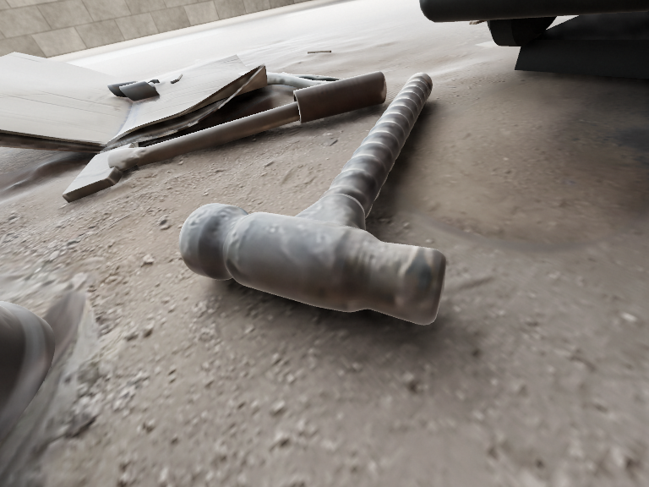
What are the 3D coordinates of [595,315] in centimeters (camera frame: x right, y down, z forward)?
(9.9, 2.6, 9.9)

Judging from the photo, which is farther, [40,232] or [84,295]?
[40,232]

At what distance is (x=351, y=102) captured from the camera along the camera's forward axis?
28.3 centimetres

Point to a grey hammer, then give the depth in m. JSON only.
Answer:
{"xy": [271, 245], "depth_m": 0.105}

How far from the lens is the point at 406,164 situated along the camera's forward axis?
0.199 meters

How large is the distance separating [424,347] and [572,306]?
0.059 meters

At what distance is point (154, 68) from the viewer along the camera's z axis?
93.2 centimetres

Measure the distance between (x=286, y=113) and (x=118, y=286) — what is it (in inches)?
8.63

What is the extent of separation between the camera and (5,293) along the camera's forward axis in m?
0.168

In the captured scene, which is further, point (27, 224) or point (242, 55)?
point (242, 55)

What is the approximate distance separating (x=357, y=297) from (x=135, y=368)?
0.101 m

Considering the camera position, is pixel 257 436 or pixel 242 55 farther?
pixel 242 55

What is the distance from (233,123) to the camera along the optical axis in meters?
0.279

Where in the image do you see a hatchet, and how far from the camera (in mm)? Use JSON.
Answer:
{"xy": [321, 103], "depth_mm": 276}

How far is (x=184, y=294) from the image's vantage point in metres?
0.142

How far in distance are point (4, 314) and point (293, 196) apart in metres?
0.159

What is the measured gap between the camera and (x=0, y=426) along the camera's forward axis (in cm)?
9.8

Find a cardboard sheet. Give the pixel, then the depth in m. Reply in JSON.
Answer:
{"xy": [52, 115], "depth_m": 0.354}

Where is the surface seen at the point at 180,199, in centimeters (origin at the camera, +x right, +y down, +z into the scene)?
(-12.0, -3.6, 22.4)

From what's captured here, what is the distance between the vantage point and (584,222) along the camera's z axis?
13.1 centimetres
